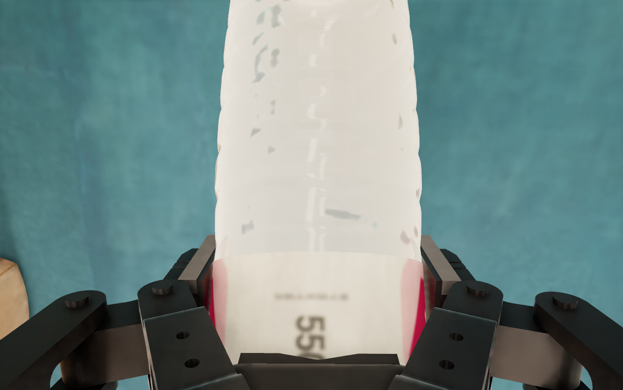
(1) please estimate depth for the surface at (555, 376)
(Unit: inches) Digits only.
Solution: 4
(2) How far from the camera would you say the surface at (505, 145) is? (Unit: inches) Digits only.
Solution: 10
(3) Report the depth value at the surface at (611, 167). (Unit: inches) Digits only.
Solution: 10
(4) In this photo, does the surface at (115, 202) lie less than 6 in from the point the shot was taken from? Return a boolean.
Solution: False
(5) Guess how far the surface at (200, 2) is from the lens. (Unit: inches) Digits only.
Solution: 9
